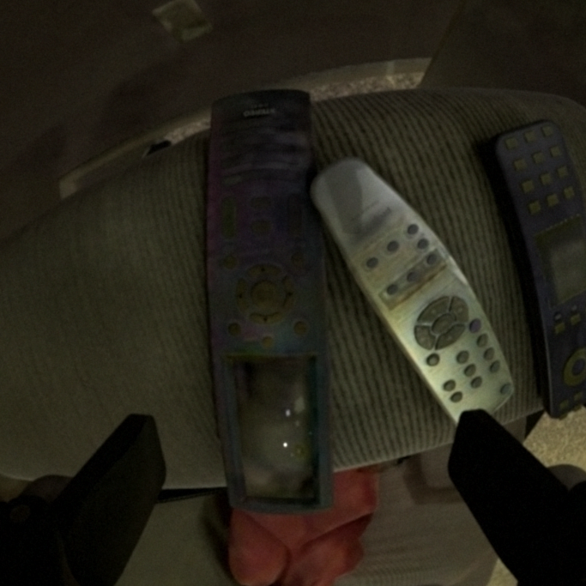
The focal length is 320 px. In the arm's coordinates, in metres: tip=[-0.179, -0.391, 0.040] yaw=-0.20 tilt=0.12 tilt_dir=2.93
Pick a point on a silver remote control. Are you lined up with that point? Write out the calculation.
Silver remote control: pixel (465, 363)
Going straight down, the gripper lands at: (319, 357)
Gap right in the picture ≈ 0.076 m
Gap up in the picture ≈ -0.005 m
Picture right, in the arm's axes = (cos(yaw), sin(yaw)) = (cos(-0.20), sin(-0.20)) = (0.980, -0.199)
Picture up, in the arm's axes = (-sin(yaw), cos(yaw)) = (0.199, 0.980)
Move = gap right × picture right + gap up × picture up = 0.076 × (0.980, -0.199) + (-0.005) × (0.199, 0.980) = (0.073, -0.020) m
New position = tip + move = (-0.179, -0.391) + (0.073, -0.020) = (-0.106, -0.411) m
Distance to move = √(0.073² + (-0.020)²) = 0.076 m
Lined up (within 0.02 m)? 0.076 ≥ 0.02, so no
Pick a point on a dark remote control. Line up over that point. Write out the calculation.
Dark remote control: pixel (576, 360)
Going straight down, the gripper lands at: (319, 357)
Gap right in the picture ≈ 0.175 m
Gap up in the picture ≈ -0.011 m
Picture right, in the arm's axes = (cos(yaw), sin(yaw)) = (cos(-0.20), sin(-0.20)) = (0.980, -0.199)
Picture up, in the arm's axes = (-sin(yaw), cos(yaw)) = (0.199, 0.980)
Move = gap right × picture right + gap up × picture up = 0.175 × (0.980, -0.199) + (-0.011) × (0.199, 0.980) = (0.169, -0.046) m
New position = tip + move = (-0.179, -0.391) + (0.169, -0.046) = (-0.010, -0.437) m
Distance to move = √(0.169² + (-0.046)²) = 0.175 m
Already lined up (within 0.02 m)? 0.175 ≥ 0.02, so no
